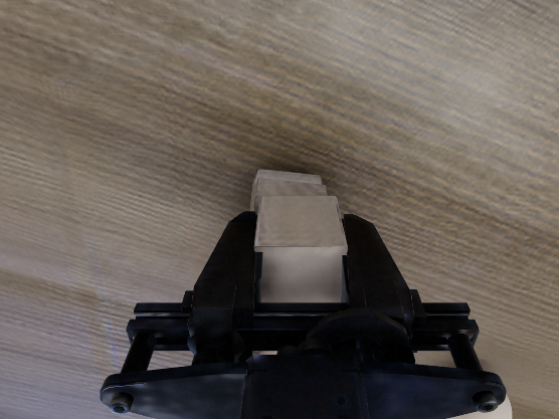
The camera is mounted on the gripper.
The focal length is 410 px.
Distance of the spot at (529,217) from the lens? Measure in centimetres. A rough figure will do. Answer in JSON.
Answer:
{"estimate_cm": 20}
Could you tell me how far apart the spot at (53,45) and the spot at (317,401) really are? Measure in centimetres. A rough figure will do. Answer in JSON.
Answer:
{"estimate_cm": 16}
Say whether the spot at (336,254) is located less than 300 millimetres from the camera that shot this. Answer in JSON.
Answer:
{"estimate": true}
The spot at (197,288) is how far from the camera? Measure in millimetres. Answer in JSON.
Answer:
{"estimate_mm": 119}
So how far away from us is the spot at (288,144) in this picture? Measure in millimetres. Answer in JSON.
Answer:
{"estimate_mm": 179}
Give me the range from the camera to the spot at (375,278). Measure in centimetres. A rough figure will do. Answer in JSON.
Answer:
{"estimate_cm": 12}
